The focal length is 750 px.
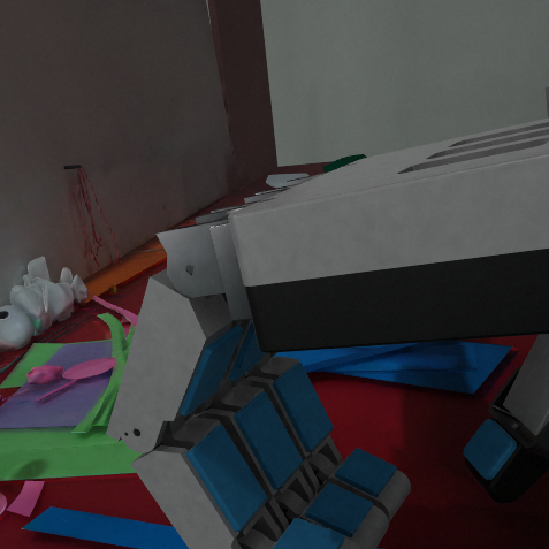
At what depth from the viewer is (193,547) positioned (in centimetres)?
23.8

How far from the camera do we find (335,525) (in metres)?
0.252

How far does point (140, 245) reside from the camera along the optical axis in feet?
3.324

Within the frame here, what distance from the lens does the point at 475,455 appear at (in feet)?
0.966

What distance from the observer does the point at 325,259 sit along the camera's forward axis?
0.605ft

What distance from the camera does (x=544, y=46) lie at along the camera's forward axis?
6.488 ft

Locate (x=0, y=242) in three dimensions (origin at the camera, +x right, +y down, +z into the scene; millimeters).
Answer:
(-276, -32, 745)

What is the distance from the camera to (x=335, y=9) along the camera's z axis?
209.7 centimetres

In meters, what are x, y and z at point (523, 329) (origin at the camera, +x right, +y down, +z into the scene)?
(0.054, 0.013, 0.168)

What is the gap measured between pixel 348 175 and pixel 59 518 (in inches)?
10.37

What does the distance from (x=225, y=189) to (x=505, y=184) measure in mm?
1152

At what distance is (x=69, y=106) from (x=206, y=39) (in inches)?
17.51

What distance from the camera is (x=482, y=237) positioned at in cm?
16.7

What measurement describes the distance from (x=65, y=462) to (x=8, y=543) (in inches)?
3.31

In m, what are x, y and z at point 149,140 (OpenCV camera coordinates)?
(-0.175, -0.179, 1.060)

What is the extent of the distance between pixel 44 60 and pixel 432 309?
2.530ft

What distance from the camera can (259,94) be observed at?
4.853 ft
